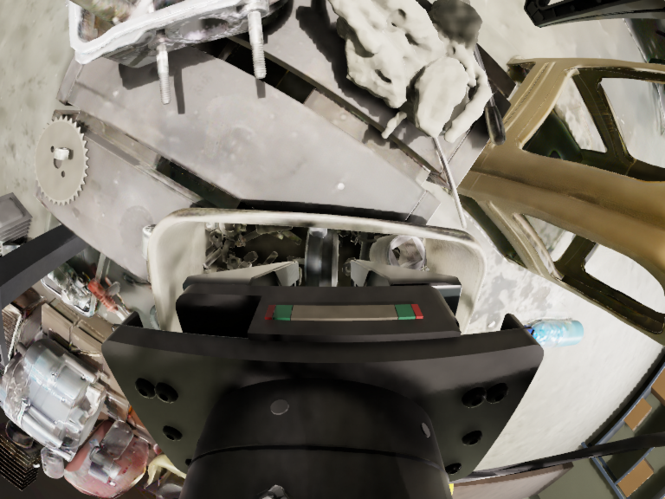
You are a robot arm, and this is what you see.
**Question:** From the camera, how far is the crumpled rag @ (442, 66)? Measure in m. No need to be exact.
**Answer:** 0.11 metres

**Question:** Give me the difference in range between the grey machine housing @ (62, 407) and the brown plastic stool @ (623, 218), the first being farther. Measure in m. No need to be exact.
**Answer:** 0.15 metres

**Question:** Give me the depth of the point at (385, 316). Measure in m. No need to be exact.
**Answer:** 0.06 metres

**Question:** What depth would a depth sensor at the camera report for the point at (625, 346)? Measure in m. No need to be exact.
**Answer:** 0.96 metres

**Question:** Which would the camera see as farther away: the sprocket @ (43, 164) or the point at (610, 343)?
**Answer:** the point at (610, 343)

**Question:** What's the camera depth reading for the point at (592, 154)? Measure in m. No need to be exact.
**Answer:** 0.49 metres

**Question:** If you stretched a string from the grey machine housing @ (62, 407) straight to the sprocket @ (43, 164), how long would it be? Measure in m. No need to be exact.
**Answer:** 0.53 metres

